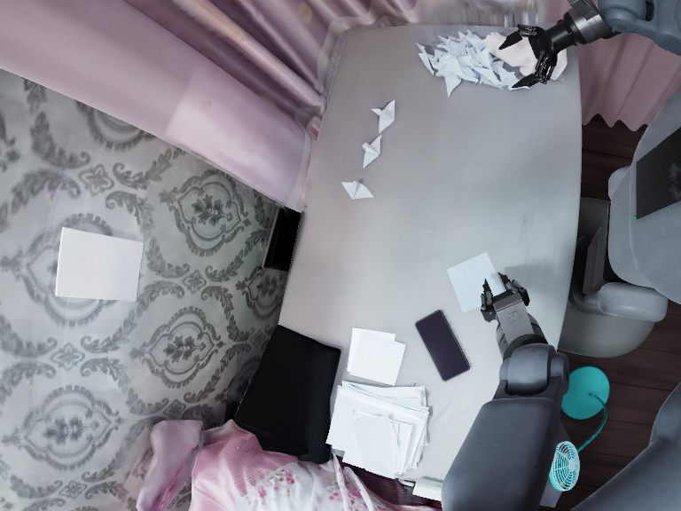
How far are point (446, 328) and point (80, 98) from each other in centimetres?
81.3

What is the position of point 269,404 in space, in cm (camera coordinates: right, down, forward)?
(-19.3, 40.3, 88.6)

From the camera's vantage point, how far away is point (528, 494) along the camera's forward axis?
0.774ft

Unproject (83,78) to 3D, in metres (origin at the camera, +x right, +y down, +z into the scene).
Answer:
(-0.382, -0.263, 0.381)

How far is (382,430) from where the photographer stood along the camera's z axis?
73.4 centimetres

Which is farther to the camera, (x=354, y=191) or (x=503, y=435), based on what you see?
(x=354, y=191)

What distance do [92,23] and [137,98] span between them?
6.08 inches

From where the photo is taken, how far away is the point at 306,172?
3.098ft

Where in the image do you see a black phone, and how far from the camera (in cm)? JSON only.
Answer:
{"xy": [455, 362], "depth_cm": 71.5}

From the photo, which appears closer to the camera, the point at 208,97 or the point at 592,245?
the point at 208,97

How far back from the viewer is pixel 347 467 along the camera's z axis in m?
0.770

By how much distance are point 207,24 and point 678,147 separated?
0.720m

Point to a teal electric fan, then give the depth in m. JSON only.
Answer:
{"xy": [584, 402], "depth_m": 1.106}

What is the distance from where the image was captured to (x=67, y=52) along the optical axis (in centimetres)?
33.8

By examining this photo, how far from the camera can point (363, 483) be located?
0.746 m

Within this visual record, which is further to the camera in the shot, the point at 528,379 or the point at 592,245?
the point at 592,245

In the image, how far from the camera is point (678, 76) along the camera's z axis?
28.65 inches

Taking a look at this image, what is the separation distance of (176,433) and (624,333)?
1394 mm

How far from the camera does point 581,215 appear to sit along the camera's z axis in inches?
40.23
